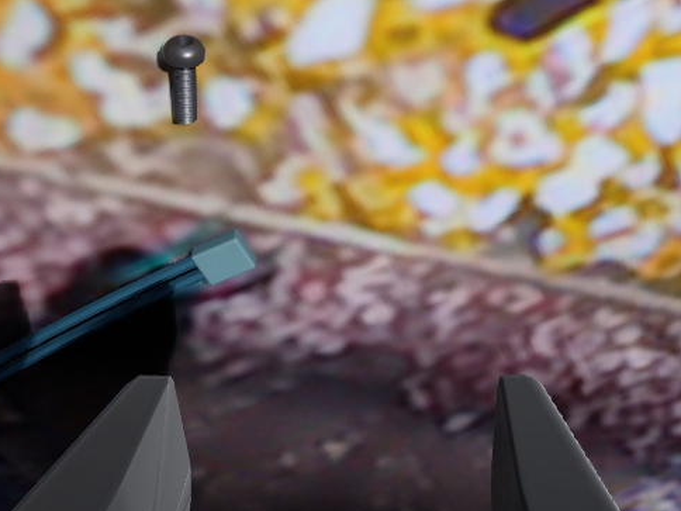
Q: At what distance from the camera does the surface at (221, 444) appear, in inches?
A: About 10.0 inches
Q: Estimate, in the real 3D scene, the distance from the teal wire at (220, 265) to the dark screw at (179, 48). [inches]
A: About 1.8 inches
Q: Distance, the surface at (598, 228) to the surface at (574, 73), in inches?
A: About 1.4 inches
Q: camera to the dark screw at (179, 48) distance pls
[inches]
A: About 7.4 inches
Q: distance camera the surface at (145, 435)
[inches]
A: About 3.3 inches
